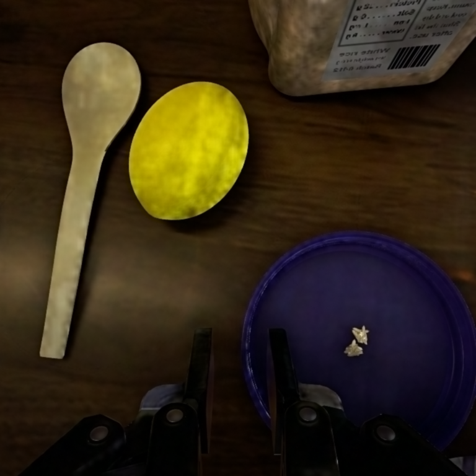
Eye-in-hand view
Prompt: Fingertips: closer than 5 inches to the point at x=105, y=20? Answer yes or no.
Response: No

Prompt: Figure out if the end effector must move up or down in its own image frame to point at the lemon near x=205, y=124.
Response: Up

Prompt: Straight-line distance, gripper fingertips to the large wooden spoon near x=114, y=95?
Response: ~5.3 inches

